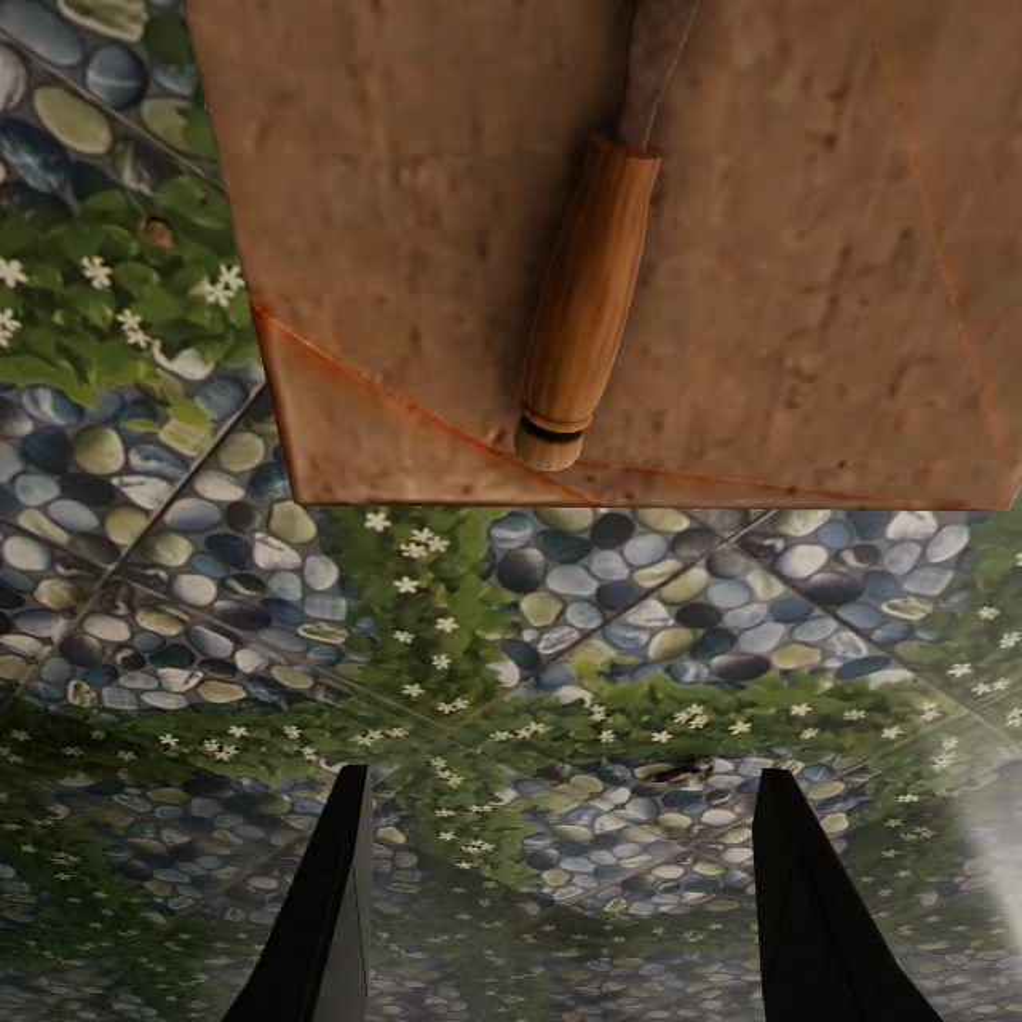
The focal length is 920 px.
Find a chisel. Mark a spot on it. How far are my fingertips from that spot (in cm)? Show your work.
Where the fingertips would meet: pixel (564, 839), depth ≈ 11.9 cm
Chisel: pixel (606, 221), depth ≈ 19.8 cm
Forward = object depth − fingertip depth = 19.8 − 11.9 = 7.9 cm
Right of the fingertips ≈ 1.3 cm
Down from the fingertips ≈ -10.4 cm
Distance = √(forward² + right² + down²) = √(7.9² + 1.3² + (-10.4)²) = 13.1 cm
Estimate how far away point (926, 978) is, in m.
1.50
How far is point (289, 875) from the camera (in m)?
1.27
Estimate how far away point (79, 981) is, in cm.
155.2
